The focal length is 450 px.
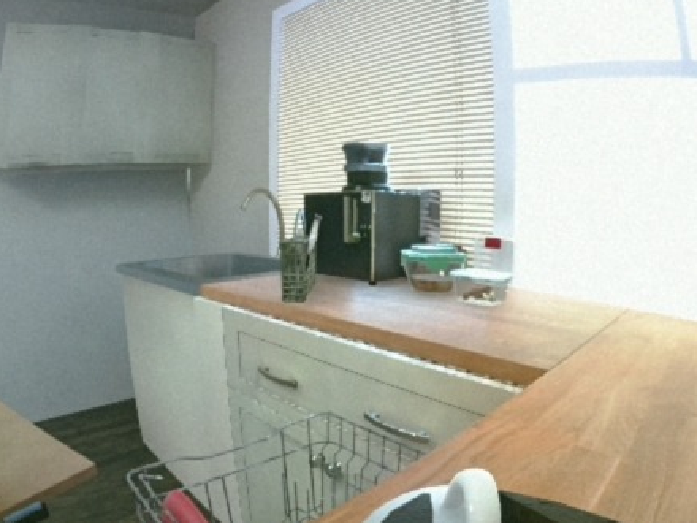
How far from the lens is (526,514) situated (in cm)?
11.4

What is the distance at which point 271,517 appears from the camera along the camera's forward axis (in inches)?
42.51

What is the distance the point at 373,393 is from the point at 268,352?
32.0 centimetres

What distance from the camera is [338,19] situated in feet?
5.687

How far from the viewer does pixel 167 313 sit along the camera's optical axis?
1.539 meters

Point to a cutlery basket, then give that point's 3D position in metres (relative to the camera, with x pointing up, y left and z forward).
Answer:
[285,246], at (0.036, 0.144, 1.044)

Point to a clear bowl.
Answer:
(434,278)

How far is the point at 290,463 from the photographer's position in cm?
98.3

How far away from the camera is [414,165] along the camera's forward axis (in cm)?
153.4

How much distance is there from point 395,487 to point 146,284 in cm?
160.2

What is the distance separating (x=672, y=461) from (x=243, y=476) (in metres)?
1.122

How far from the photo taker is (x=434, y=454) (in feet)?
1.180

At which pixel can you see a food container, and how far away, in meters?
(480, 290), 0.983 meters

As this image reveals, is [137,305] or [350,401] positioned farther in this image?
[137,305]

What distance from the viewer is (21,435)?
578 millimetres

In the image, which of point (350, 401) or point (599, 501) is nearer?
point (599, 501)

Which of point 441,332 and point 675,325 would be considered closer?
point 441,332

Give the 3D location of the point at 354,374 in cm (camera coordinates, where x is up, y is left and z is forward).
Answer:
(-20.5, -1.0, 80.7)

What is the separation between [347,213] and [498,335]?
0.633 metres

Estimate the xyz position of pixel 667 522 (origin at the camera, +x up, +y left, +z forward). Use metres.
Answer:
(-0.178, -0.233, 0.231)
